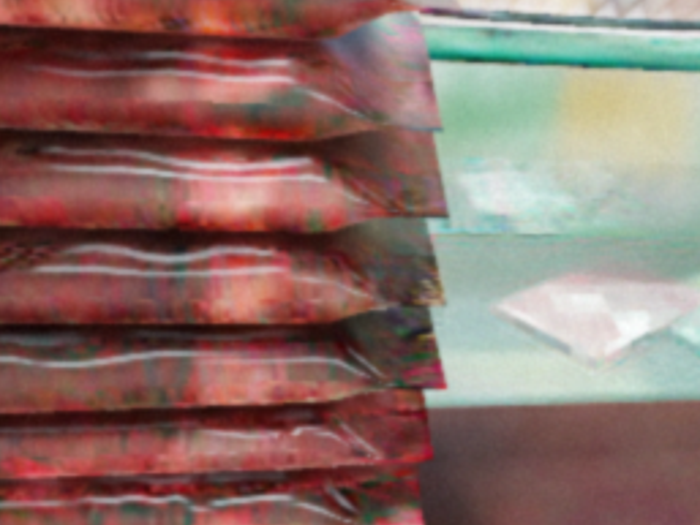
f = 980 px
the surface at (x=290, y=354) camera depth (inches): 6
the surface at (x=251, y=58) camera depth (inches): 6
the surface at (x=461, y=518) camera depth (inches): 9
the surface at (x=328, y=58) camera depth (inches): 6
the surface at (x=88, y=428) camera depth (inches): 6
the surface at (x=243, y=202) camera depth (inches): 6
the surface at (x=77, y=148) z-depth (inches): 6
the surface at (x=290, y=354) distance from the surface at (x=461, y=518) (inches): 4
